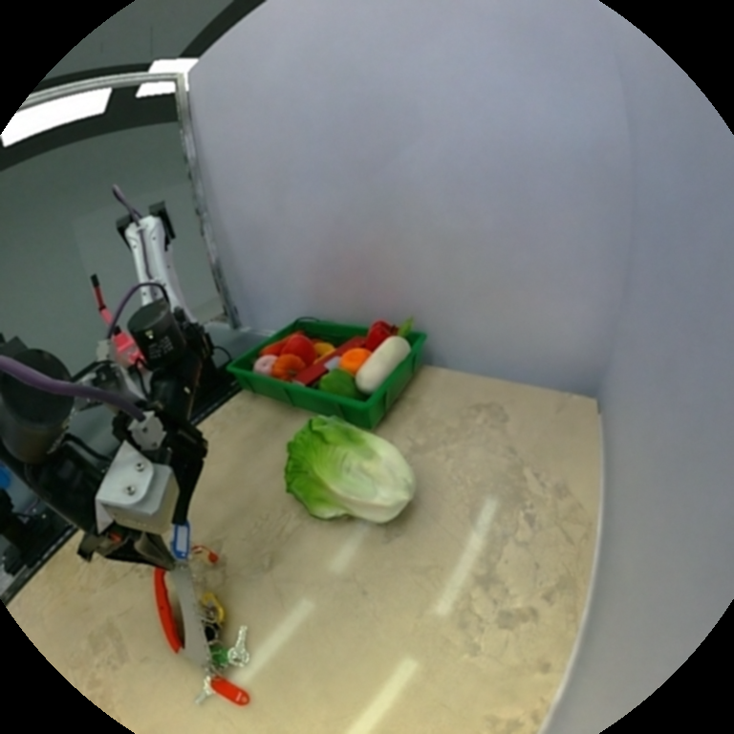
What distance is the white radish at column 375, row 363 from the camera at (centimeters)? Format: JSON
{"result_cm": 48.0}
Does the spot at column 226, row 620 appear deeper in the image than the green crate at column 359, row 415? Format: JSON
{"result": false}
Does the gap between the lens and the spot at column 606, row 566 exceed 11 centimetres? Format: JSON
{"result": true}
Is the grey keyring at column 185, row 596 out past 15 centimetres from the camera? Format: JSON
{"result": true}
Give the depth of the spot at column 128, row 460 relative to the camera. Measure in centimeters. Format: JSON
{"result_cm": 14.3}
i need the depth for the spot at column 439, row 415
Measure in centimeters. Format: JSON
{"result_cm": 48.0}
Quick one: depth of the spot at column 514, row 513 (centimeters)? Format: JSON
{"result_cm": 30.4}
